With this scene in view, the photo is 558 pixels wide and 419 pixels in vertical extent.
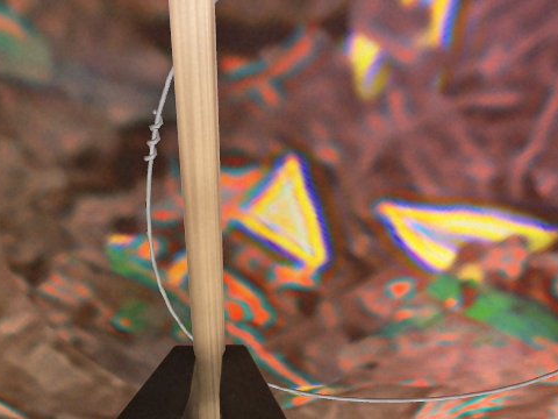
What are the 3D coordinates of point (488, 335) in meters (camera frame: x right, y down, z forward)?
(0.056, 0.033, 0.177)

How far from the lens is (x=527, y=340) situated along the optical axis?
176 mm

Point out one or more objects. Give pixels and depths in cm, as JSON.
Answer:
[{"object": "thin wooden stick", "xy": [202, 122], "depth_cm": 8.2}]

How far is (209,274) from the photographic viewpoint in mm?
97

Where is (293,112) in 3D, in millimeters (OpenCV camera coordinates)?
(3, -20, 139)

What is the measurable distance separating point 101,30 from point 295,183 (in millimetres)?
53

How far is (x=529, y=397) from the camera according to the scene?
19.0 cm

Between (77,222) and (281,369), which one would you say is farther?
(281,369)

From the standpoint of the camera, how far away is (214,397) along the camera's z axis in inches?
4.44

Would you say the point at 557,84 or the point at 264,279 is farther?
the point at 264,279

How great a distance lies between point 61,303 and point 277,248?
0.06 m

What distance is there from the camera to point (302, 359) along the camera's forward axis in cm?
18.1

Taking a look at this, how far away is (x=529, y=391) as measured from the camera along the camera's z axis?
0.617 feet

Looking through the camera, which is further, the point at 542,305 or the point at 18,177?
the point at 542,305

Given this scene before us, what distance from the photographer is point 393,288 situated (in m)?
0.17

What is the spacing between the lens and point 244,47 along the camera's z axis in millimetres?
130

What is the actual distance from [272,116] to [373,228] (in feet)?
0.12
